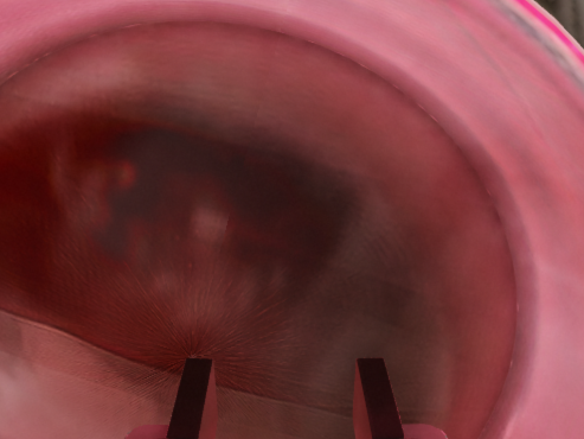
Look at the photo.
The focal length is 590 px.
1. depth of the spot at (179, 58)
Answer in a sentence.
Judging by eye, the spot at (179, 58) is 16.5 centimetres from the camera.
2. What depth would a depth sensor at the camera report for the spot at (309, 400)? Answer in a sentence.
Along the camera's viewing axis, the spot at (309, 400) is 19.9 centimetres out.
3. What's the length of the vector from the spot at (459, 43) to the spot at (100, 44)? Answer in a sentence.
The real-world distance between the spot at (459, 43) and the spot at (100, 44) is approximately 10.4 centimetres.
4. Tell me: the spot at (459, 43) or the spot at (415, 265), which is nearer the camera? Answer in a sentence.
Looking at the spot at (459, 43) and the spot at (415, 265), what sits nearer the lens is the spot at (459, 43).
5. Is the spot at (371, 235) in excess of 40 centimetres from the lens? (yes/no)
no
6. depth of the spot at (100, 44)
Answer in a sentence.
Relative to the camera, the spot at (100, 44) sits at a depth of 16.4 centimetres.
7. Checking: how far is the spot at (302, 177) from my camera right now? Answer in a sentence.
Measured from the camera, the spot at (302, 177) is 17.6 centimetres away.
